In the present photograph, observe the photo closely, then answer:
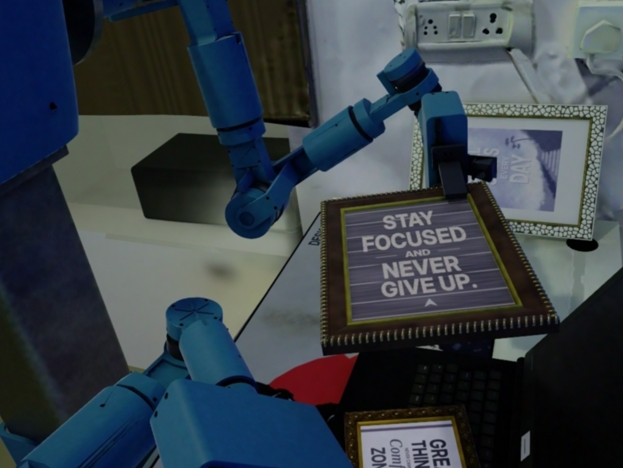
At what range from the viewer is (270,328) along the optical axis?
98.7 centimetres

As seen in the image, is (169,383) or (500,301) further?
(169,383)

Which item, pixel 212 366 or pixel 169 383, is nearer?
pixel 212 366

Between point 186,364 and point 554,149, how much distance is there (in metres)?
0.84

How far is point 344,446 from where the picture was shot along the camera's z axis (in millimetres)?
745

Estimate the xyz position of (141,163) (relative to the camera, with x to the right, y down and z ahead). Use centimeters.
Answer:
(-49.4, -20.4, 172.6)

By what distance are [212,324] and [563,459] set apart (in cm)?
38.0

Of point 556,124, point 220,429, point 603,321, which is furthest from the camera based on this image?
point 556,124

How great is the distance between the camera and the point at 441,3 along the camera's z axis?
1067 millimetres

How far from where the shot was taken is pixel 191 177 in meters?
1.65

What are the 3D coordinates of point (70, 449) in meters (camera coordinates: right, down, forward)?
(-0.183, 0.163, 0.449)

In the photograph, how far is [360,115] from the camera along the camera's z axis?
0.90 m

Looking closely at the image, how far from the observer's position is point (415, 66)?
85.2 cm

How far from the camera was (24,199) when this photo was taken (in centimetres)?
61.0

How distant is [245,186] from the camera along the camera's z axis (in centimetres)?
89.8

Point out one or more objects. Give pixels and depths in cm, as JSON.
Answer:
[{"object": "white switch board", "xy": [470, 37], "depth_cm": 107.4}, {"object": "white plug", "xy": [598, 43], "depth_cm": 94.6}]

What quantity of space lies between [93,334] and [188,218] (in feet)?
3.37

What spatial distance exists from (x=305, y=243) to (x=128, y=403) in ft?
2.39
